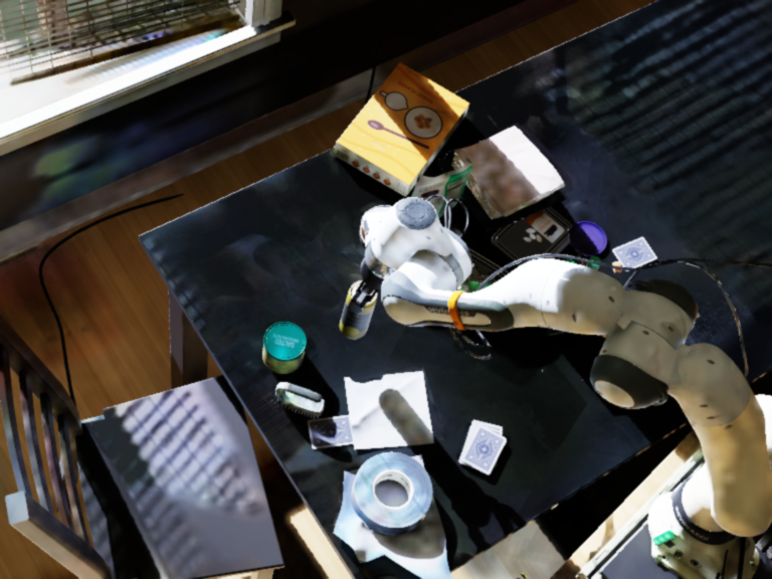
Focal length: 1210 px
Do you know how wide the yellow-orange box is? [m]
0.20
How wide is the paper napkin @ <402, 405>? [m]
0.17
